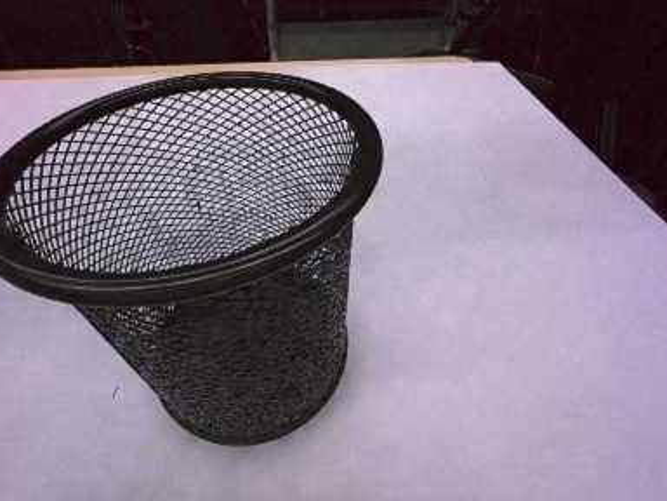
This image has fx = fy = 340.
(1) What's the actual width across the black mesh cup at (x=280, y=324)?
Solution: 102 mm.
